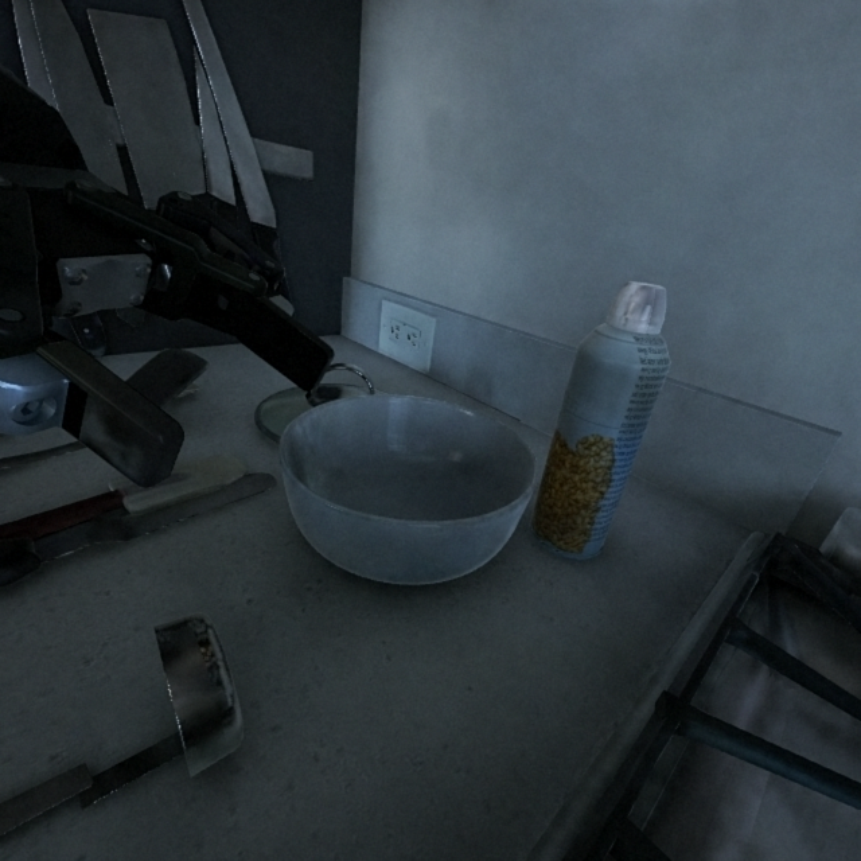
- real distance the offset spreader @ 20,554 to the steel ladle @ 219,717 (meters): 0.180
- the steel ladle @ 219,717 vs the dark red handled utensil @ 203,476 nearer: steel ladle
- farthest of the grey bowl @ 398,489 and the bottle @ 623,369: grey bowl
